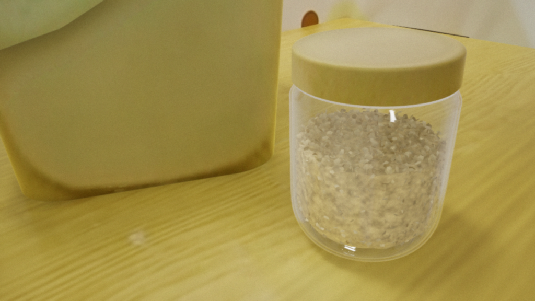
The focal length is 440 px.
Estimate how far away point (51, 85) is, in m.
0.258
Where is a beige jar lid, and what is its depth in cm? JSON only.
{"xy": [324, 57], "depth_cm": 19.5}
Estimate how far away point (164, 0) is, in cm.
25.0
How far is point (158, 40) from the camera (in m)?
0.261
